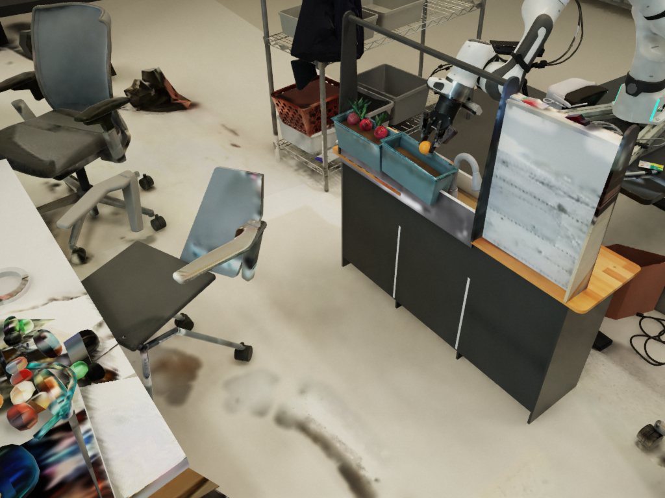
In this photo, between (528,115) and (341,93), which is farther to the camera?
(341,93)

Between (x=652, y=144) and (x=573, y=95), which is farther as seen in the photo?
(x=573, y=95)

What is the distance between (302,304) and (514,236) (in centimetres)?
100.4

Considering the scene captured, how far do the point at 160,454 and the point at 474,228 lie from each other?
3.552 feet

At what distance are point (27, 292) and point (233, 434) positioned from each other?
31.19 inches

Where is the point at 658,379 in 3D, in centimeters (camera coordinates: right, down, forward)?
(116.8, 46.9, 212.0)

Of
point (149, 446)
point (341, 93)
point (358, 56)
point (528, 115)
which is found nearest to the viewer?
point (149, 446)

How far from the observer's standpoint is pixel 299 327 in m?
2.342

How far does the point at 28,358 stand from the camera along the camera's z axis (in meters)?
1.441

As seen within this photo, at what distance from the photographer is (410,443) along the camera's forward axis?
76.24 inches

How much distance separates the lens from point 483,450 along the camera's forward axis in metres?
1.911

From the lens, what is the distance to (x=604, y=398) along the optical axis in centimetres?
206.1

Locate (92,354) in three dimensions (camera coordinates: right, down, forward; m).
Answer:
(-0.588, 0.259, 1.449)

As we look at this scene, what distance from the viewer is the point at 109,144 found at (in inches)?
98.23

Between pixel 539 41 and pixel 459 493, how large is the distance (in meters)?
1.348

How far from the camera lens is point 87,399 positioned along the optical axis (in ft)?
4.413

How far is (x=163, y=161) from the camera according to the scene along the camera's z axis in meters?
3.335
